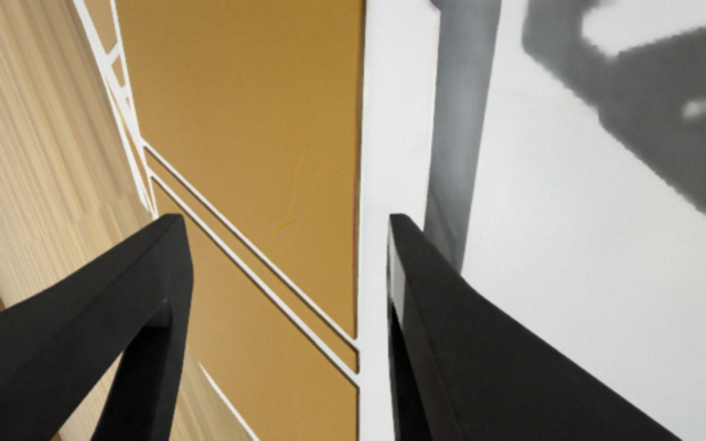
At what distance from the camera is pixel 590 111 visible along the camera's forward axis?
0.137m

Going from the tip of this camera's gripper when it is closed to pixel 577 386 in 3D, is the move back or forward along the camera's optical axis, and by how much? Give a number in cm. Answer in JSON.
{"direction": "back", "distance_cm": 5.8}

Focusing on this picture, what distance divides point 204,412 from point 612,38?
1.414 feet

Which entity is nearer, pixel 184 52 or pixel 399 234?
pixel 399 234

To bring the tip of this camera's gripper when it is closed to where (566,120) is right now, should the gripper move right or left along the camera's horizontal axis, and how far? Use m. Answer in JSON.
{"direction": "right", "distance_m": 0.055}

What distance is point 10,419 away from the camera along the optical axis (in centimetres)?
6.0

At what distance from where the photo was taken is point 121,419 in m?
0.098

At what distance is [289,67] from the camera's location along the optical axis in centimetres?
18.3

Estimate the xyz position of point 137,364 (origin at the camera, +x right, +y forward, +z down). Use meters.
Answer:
(-0.032, 0.102, 0.021)

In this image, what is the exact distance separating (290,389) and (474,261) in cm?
12.4

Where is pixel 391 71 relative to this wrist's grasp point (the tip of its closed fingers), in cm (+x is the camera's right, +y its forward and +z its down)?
(1.9, 3.6, -3.7)

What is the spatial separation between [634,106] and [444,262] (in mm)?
63

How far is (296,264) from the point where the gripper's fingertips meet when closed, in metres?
0.108

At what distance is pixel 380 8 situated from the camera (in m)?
0.148

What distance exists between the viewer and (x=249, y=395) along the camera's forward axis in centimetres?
32.8

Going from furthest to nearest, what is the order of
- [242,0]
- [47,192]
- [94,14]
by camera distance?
1. [47,192]
2. [94,14]
3. [242,0]

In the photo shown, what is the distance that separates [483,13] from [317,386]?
15.2cm

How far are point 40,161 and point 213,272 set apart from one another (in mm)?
449

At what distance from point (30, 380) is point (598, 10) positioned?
11.2cm

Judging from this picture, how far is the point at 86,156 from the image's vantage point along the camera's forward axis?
507 mm

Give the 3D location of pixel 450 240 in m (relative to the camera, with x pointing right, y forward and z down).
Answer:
(0.026, 0.188, 0.006)

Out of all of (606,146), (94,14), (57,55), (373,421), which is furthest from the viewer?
(57,55)

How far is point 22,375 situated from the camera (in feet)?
0.203

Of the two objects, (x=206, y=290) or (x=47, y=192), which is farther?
(x=47, y=192)

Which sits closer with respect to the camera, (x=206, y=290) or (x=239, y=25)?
(x=239, y=25)

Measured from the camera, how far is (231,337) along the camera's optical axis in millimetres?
317

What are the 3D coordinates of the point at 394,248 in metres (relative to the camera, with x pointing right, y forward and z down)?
(0.006, 0.097, 0.004)
